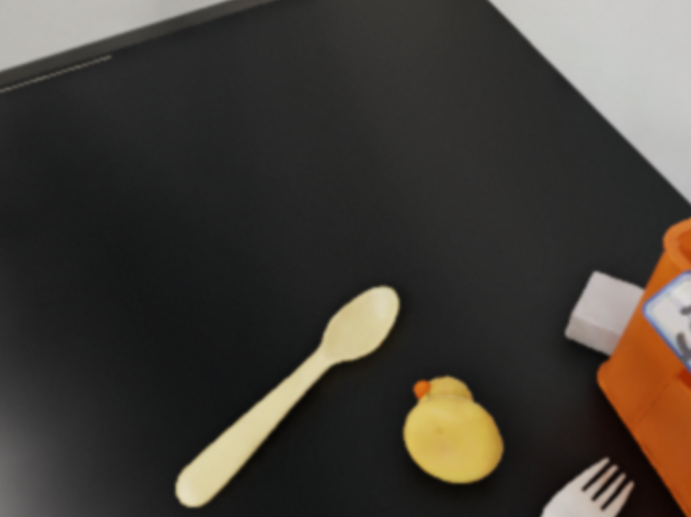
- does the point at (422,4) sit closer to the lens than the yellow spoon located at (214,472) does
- No
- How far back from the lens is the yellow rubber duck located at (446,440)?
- Approximately 27.5 cm.
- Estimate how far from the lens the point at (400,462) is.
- I'd estimate 30.4 cm.
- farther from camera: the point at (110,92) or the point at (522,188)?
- The point at (110,92) sits farther back.
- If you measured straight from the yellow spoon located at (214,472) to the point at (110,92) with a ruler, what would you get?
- About 35.4 cm, straight-line.
